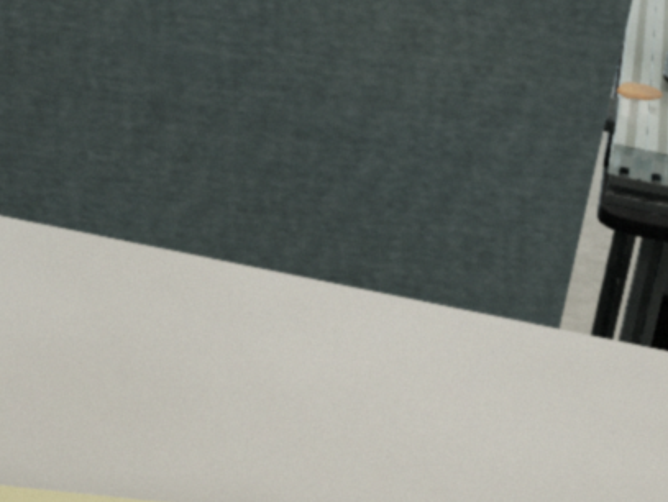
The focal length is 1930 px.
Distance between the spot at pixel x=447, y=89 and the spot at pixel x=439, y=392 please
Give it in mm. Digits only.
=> 305
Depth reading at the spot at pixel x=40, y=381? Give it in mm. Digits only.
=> 612
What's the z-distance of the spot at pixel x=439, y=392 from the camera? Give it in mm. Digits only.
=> 649
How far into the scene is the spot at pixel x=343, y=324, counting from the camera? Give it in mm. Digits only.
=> 690
